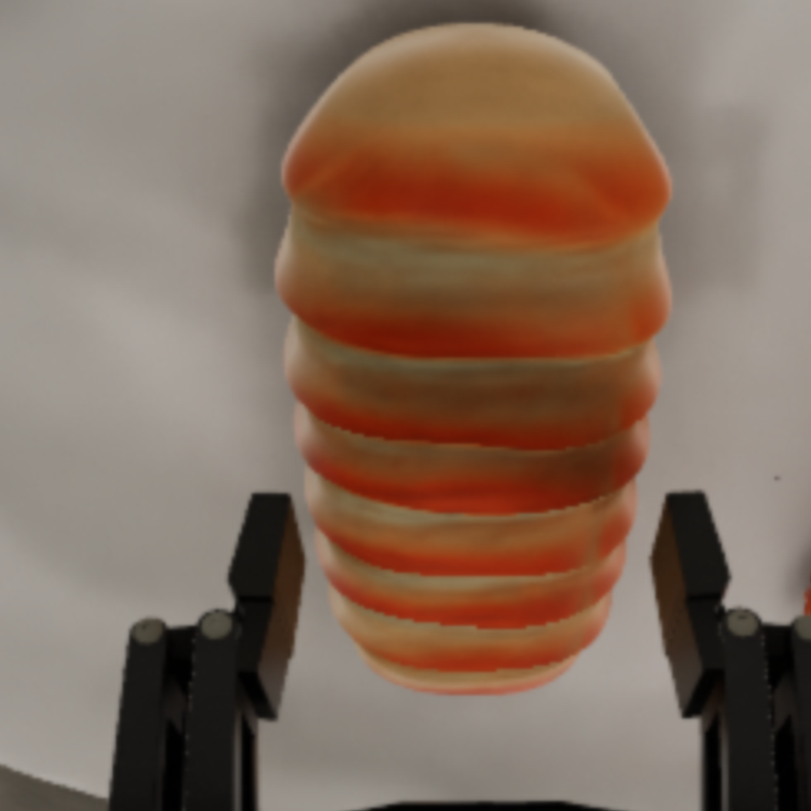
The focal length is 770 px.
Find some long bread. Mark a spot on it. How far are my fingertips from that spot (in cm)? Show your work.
Where the fingertips would meet: at (477, 544), depth ≈ 12.1 cm
Long bread: at (475, 286), depth ≈ 9.9 cm
Ahead = object depth − fingertip depth = 9.9 − 12.1 = -2.2 cm
Right of the fingertips ≈ -0.1 cm
Down from the fingertips ≈ -4.0 cm
Distance = √(ahead² + right² + down²) = √((-2.2)² + (-0.1)² + (-4.0)²) = 4.6 cm
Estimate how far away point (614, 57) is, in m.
0.122
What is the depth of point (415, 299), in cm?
10.0
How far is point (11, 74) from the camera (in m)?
0.120
